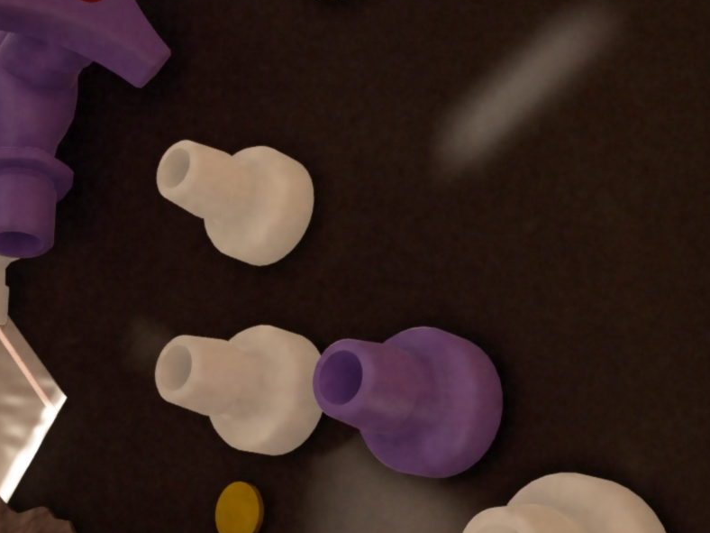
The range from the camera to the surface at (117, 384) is 9 inches.
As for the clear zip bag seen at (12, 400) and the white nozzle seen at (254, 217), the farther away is the clear zip bag.
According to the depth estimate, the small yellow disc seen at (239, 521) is 7 inches from the camera.
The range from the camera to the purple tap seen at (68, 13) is 9 inches.
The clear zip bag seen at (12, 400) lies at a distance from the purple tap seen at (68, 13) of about 4 inches.
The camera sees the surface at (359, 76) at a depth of 8 inches.
